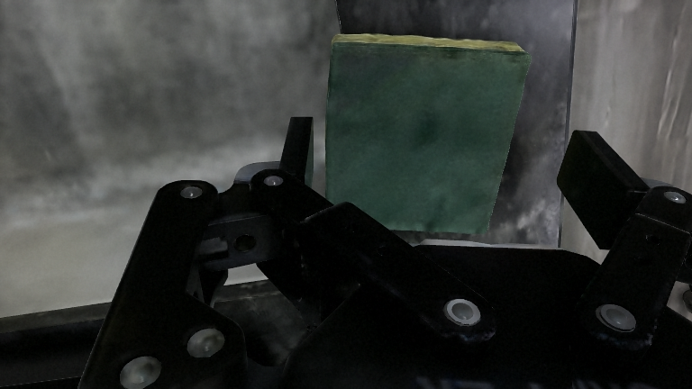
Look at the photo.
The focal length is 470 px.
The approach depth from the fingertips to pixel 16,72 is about 166 mm.
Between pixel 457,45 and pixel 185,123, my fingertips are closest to pixel 457,45.
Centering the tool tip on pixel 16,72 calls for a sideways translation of 263 mm to the left.
